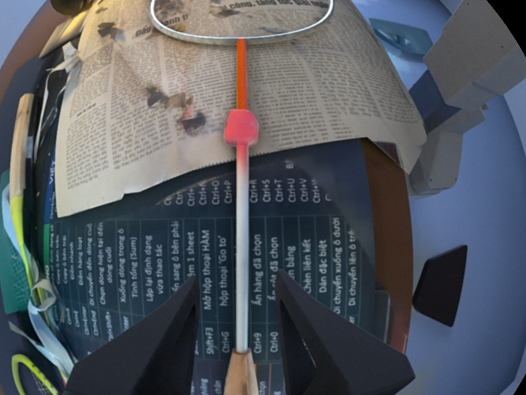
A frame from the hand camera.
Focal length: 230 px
> Measure the gap from the fingertips to the point at column 149, row 7.
Around 301 mm.
> Measure the gap from the fingertips to the point at column 279, row 187.
Around 82 mm.
> Measure the gap from the fingertips to the point at column 26, row 194.
Around 244 mm.
